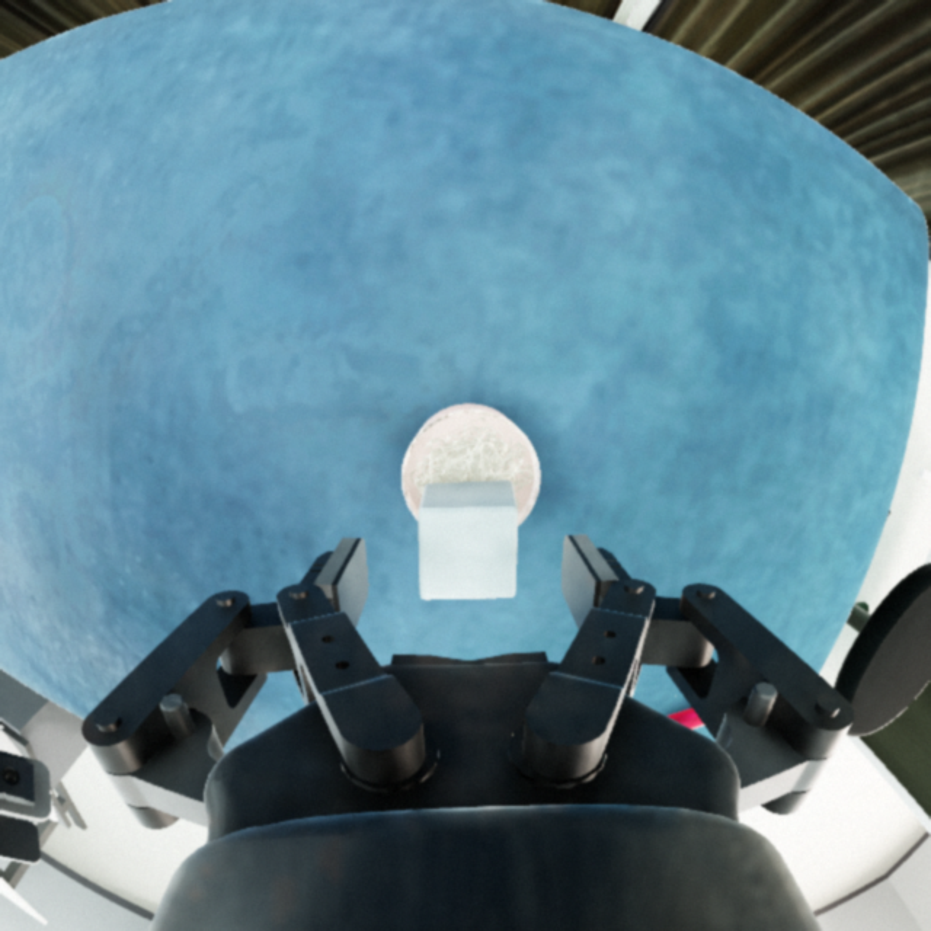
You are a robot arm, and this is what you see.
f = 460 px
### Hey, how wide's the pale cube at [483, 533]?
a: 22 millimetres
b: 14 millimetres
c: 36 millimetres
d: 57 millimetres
c

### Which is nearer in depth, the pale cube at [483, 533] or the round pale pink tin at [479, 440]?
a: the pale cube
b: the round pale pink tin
a

